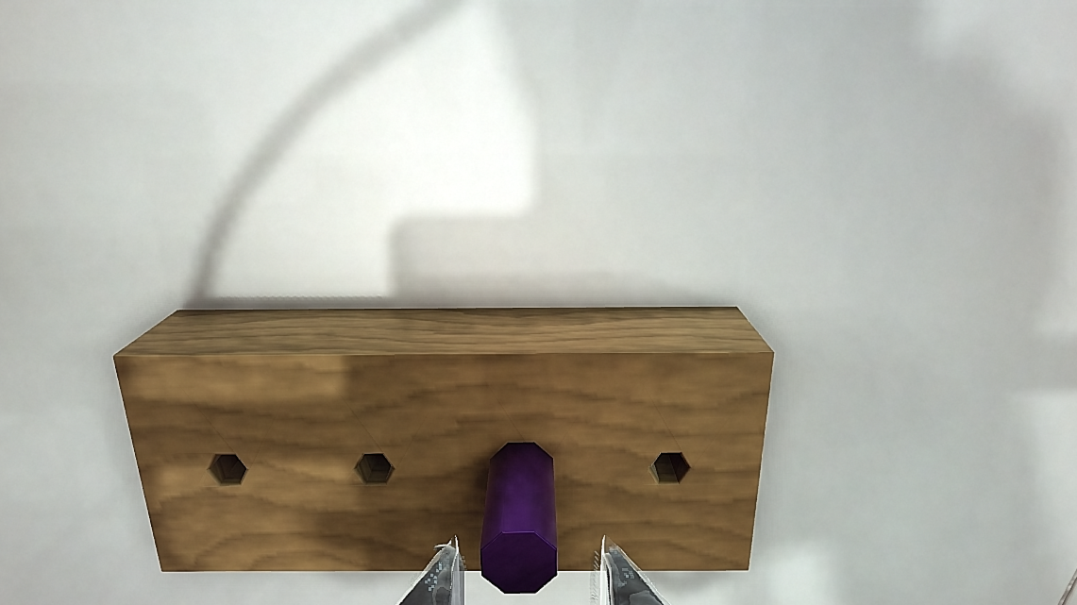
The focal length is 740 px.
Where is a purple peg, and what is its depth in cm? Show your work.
Location: (524, 538)
Opposite edges: (483, 517), (555, 517)
Size in pixels = 555 − 483 = 72 px
Actual size ≈ 1.1 cm
Depth = focal length × actual size / size in pixels = 740 × 1.1 / 72 = 11.3 cm
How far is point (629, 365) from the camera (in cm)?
12.3
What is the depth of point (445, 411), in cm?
12.6
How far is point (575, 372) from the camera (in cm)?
12.3
